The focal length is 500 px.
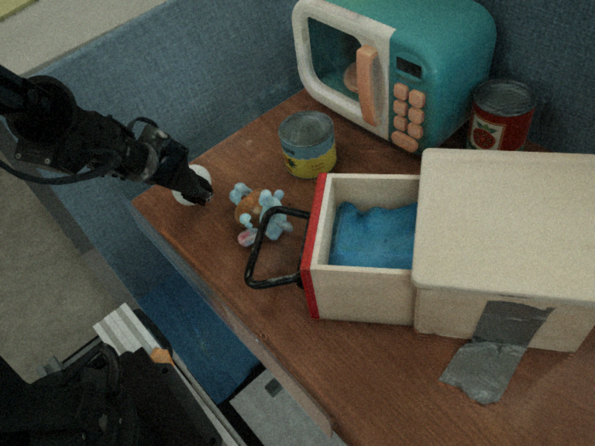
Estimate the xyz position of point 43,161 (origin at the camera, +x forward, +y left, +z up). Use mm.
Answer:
(345, 176, 43)

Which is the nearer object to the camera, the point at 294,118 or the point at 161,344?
the point at 161,344

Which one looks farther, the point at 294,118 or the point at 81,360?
the point at 294,118

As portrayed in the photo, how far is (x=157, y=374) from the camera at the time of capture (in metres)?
0.426

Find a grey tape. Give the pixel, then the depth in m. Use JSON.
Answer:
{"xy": [494, 329], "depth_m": 0.420}

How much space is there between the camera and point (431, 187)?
42.9 cm

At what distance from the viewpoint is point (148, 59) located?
2.087ft

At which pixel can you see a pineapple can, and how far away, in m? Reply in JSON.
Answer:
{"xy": [301, 138], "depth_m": 0.569}

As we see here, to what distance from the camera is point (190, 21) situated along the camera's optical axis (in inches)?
25.87

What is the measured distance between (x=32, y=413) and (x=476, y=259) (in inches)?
12.20

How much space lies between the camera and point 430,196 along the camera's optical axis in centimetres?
42.3

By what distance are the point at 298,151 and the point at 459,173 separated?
19.4cm

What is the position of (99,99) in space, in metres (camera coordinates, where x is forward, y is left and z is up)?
(0.612, 0.243, 0.152)

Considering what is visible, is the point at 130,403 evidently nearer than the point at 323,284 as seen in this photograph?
Yes

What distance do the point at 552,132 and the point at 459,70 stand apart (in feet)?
0.488

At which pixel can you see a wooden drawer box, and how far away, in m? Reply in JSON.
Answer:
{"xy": [484, 235], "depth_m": 0.390}

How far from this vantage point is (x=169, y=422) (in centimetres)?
39.8

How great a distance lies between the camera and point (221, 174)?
623mm

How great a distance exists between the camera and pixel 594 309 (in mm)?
369

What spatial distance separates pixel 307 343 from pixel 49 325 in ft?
3.580
